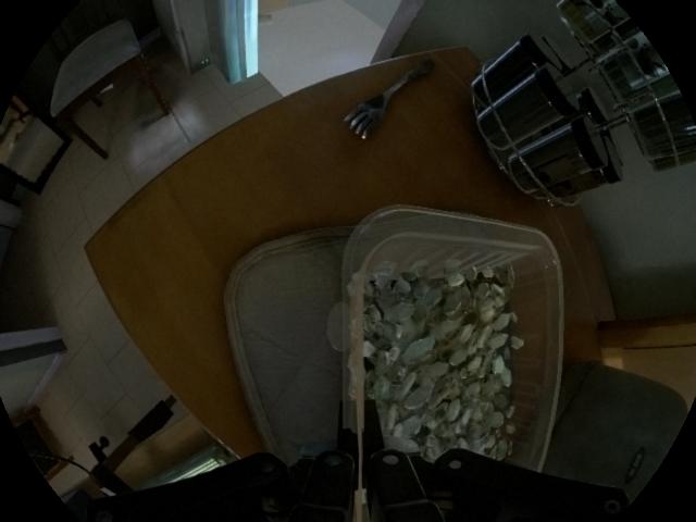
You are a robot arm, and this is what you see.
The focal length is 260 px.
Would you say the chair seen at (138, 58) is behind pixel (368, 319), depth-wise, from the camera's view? yes
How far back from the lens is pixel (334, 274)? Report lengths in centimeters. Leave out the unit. 15.1
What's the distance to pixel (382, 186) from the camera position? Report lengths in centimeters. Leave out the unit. 18.0
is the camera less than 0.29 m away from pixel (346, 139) yes
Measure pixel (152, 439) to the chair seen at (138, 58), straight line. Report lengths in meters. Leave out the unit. 1.210
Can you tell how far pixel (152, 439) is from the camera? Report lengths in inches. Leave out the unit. 8.1
